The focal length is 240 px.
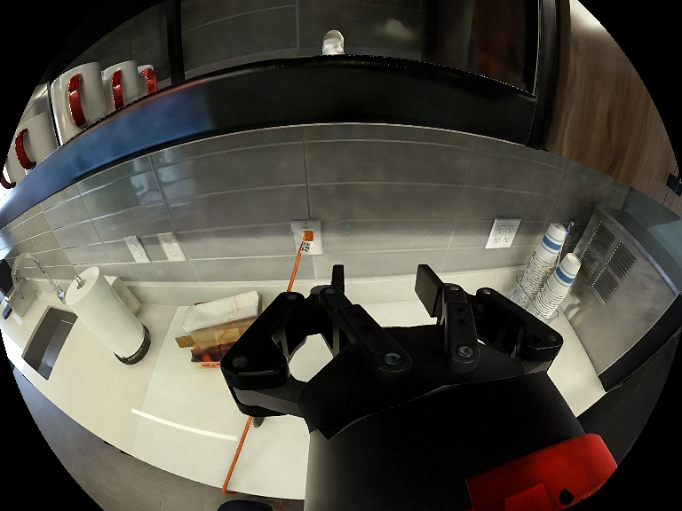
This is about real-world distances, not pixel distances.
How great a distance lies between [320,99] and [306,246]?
457mm

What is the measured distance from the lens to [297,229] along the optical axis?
606 millimetres

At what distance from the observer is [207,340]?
0.610m

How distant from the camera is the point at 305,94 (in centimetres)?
14.3

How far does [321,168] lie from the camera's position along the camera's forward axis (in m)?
0.512

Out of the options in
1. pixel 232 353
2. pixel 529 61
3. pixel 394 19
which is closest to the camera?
pixel 232 353

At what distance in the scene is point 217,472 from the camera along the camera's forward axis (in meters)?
0.356

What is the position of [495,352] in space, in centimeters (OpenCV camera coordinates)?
(5.9, 3.7, 7.4)

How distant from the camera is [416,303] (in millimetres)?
784

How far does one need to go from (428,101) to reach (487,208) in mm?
571

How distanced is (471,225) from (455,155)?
0.231 meters

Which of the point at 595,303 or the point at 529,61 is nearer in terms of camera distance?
the point at 529,61

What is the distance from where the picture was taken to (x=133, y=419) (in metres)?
0.404

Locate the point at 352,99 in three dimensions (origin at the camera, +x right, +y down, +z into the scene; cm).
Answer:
(0.9, -11.2, 14.8)

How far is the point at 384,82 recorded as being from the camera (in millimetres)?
139

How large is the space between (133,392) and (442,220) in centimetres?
109.1

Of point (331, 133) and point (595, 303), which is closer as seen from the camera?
point (331, 133)
